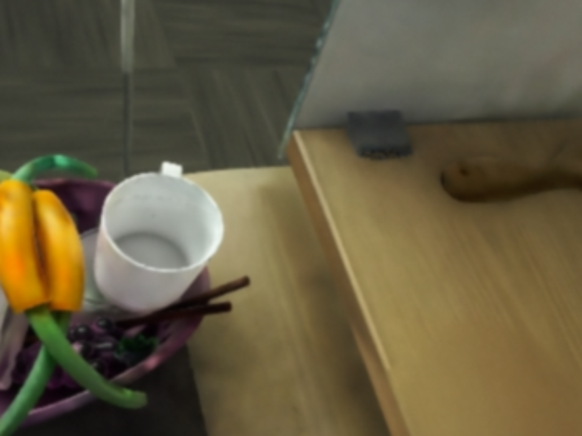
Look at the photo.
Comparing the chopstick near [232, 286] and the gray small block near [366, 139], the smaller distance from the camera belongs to the chopstick.
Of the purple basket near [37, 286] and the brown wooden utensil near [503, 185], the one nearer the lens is the purple basket.
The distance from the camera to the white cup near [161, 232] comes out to 389mm.
